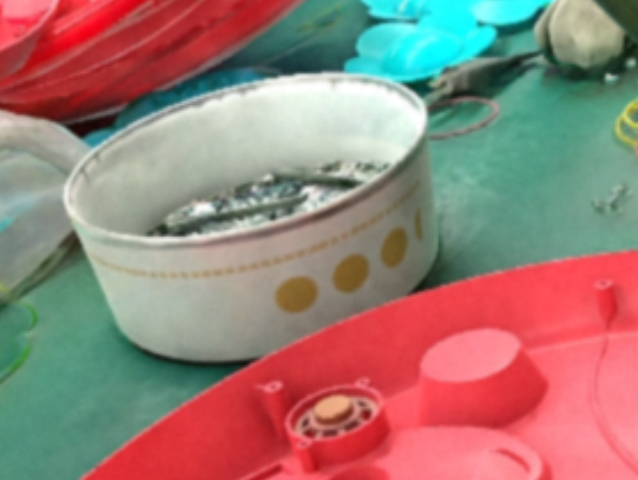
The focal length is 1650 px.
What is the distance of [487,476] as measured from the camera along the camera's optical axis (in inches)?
18.76

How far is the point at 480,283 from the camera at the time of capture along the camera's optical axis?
55.1cm

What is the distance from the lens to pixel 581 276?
1.786ft

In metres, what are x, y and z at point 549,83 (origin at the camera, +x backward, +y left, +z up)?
(-0.777, -0.109, 0.074)

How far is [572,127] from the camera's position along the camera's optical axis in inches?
28.59

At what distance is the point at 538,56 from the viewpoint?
812 millimetres

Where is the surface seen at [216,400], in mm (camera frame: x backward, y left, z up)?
(-529, 33, -51)

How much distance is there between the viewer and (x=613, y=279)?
541 millimetres

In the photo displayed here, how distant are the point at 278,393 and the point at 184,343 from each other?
89 millimetres

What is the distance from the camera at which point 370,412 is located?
514 millimetres

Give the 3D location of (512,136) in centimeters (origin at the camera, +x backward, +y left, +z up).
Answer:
(-73.2, -8.6, 4.6)

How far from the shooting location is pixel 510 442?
1.603 ft

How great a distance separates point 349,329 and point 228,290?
0.189ft

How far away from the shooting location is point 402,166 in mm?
597

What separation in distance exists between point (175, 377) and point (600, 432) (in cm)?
18.0
